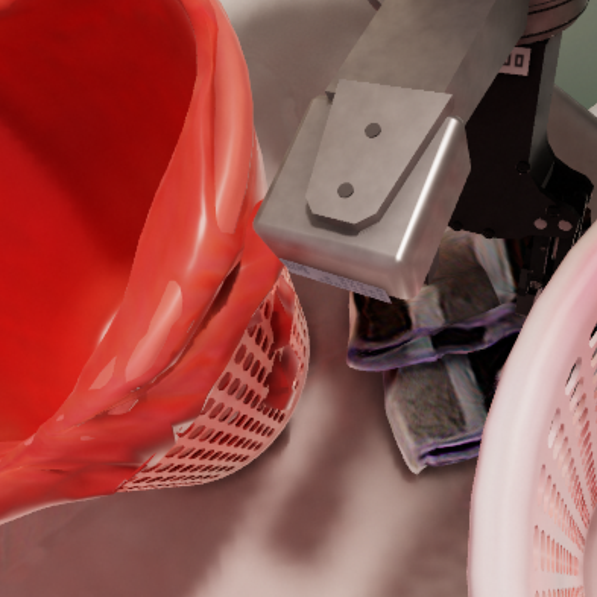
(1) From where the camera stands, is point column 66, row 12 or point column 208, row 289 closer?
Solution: point column 208, row 289
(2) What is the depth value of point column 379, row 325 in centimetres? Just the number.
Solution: 40.7
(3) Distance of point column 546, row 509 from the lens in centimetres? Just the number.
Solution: 19.3
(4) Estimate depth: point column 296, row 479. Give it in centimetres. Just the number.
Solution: 44.0
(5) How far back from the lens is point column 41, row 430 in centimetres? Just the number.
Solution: 20.5
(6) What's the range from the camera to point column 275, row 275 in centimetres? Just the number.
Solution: 24.3
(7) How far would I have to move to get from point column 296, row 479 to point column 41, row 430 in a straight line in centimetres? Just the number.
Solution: 26.4
